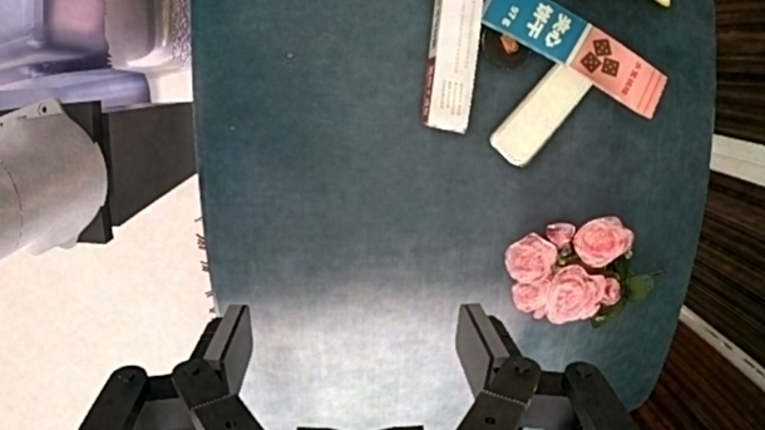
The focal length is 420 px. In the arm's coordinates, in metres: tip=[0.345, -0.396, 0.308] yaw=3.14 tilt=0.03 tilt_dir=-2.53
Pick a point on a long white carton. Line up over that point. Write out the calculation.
Long white carton: pixel (457, 57)
Spot straight below the gripper: (340, 169)
Gap right in the image ~ 0.114 m
Gap up in the image ~ 0.120 m
Image right, in the arm's axes = (cos(yaw), sin(yaw)) = (cos(3.14), sin(3.14)) = (-1.000, 0.002)
Image up, in the arm's axes = (-sin(yaw), cos(yaw)) = (-0.002, -1.000)
Move = gap right * image right + gap up * image up = 0.114 * (-1.000, 0.002) + 0.120 * (-0.002, -1.000) = (-0.114, -0.120) m
New position = tip + move = (0.345, -0.396) + (-0.114, -0.120) = (0.231, -0.516) m
Distance to move = sqrt((-0.114)**2 + (-0.120)**2) = 0.166 m
Already lined up (within 0.02 m)? 0.166 >= 0.02, so no
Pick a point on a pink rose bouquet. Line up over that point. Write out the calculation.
Pink rose bouquet: pixel (576, 276)
Spot straight below the gripper: (340, 169)
Gap right in the image ~ 0.253 m
Gap up in the image ~ -0.101 m
Image right, in the arm's axes = (cos(yaw), sin(yaw)) = (cos(3.14), sin(3.14)) = (-1.000, 0.002)
Image up, in the arm's axes = (-sin(yaw), cos(yaw)) = (-0.002, -1.000)
Move = gap right * image right + gap up * image up = 0.253 * (-1.000, 0.002) + (-0.101) * (-0.002, -1.000) = (-0.253, 0.102) m
New position = tip + move = (0.345, -0.396) + (-0.253, 0.102) = (0.092, -0.294) m
Distance to move = sqrt((-0.253)**2 + 0.102**2) = 0.273 m
Already lined up (within 0.02 m)? 0.273 >= 0.02, so no
